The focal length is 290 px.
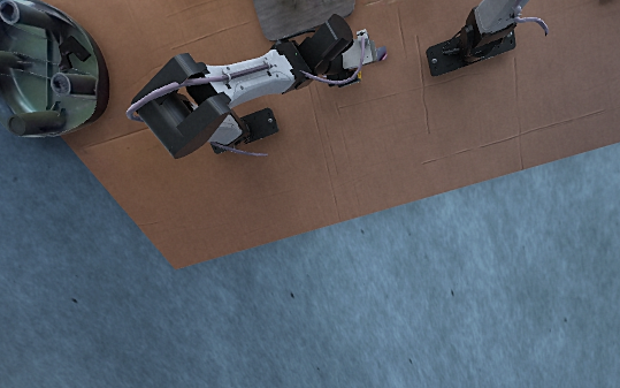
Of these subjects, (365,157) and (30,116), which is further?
(30,116)

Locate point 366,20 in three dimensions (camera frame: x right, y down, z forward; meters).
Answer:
(0.148, -0.434, 0.731)

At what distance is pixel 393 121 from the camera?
777 millimetres

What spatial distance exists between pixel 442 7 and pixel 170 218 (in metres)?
0.971

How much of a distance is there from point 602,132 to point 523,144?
19.1 cm

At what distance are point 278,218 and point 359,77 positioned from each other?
46.2cm

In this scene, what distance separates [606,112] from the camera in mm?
676

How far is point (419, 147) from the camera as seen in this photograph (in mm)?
781

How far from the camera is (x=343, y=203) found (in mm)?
859

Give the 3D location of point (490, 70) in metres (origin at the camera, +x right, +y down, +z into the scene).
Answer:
(0.463, -0.312, 0.705)

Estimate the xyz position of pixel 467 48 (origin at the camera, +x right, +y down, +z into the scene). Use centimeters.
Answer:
(34.1, -31.0, 60.1)

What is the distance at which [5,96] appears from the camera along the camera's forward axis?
0.953 metres

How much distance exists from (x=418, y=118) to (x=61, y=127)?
40.96 inches

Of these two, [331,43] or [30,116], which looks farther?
[30,116]

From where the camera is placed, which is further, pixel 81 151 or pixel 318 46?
pixel 81 151

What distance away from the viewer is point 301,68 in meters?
0.559

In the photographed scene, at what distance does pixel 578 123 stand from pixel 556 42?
0.698 feet

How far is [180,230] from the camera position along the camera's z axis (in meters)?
0.978

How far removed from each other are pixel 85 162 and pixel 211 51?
21.16 inches

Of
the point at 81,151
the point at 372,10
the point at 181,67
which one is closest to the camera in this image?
the point at 181,67

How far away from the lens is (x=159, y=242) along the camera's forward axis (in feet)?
3.291

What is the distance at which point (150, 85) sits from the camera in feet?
1.381

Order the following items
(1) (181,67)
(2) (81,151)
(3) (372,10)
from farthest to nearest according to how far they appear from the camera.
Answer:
(2) (81,151) > (3) (372,10) > (1) (181,67)
